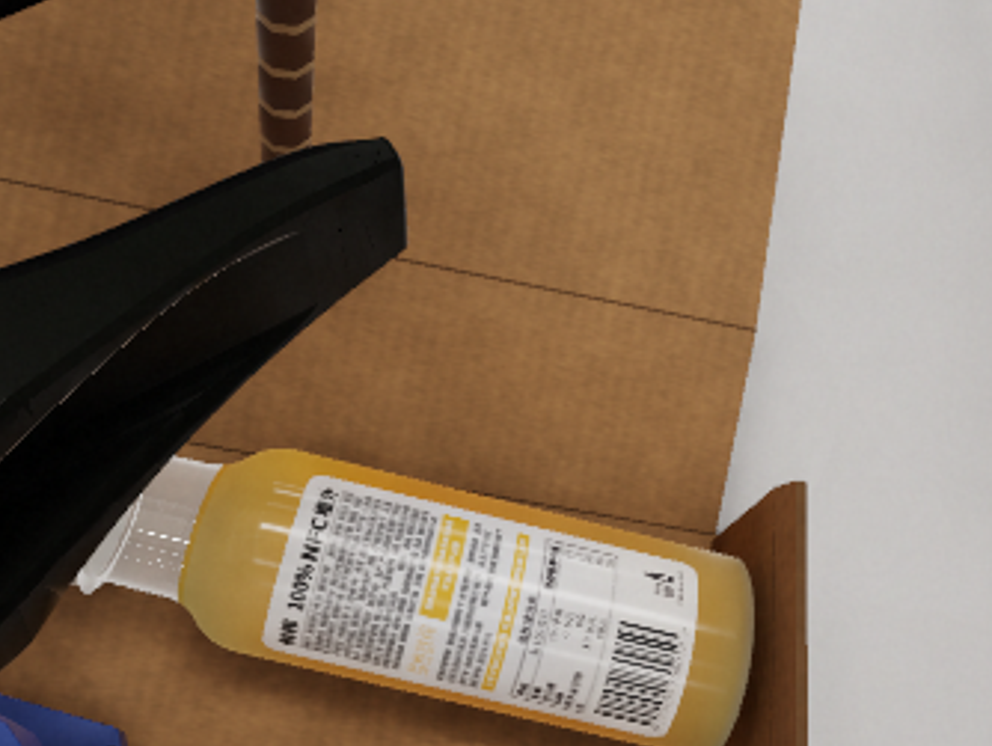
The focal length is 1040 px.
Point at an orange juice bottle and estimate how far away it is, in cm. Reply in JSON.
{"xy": [429, 601], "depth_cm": 25.5}
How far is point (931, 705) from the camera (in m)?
0.322
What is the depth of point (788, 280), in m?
0.388
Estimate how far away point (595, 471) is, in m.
0.327
